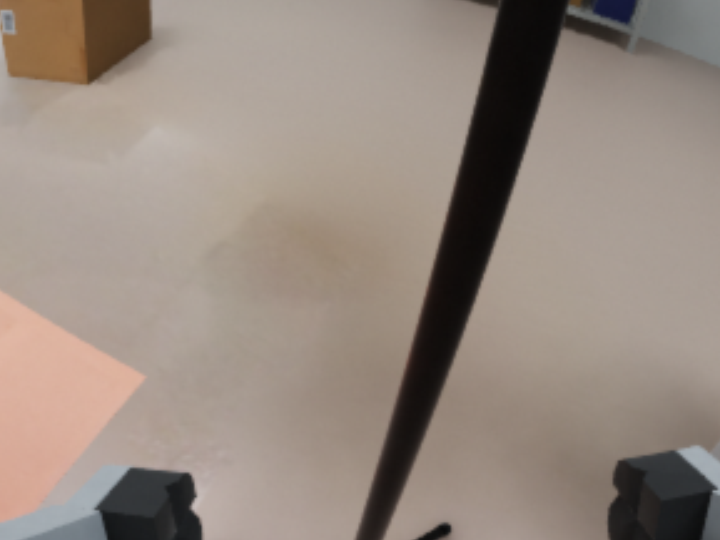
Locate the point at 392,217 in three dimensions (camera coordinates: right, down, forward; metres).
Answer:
(0.060, -0.097, 1.069)

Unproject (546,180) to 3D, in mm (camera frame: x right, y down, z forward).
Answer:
(426, -203, 1256)

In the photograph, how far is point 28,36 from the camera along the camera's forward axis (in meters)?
1.28

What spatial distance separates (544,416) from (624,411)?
13.4 cm

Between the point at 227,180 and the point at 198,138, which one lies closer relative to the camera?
the point at 227,180

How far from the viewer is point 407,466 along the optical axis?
0.30 metres

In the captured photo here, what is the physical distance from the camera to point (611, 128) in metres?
1.56

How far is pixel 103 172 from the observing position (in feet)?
3.50

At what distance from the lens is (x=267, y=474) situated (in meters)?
0.65

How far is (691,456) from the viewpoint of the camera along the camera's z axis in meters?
0.08

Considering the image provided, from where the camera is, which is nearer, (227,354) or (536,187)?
(227,354)

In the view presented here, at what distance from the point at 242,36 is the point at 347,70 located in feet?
1.35

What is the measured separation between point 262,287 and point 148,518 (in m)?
0.83

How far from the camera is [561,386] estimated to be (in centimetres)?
80.4

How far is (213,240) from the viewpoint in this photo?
0.96m

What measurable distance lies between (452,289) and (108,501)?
6.28 inches

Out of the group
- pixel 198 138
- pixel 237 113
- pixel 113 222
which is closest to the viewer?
pixel 113 222
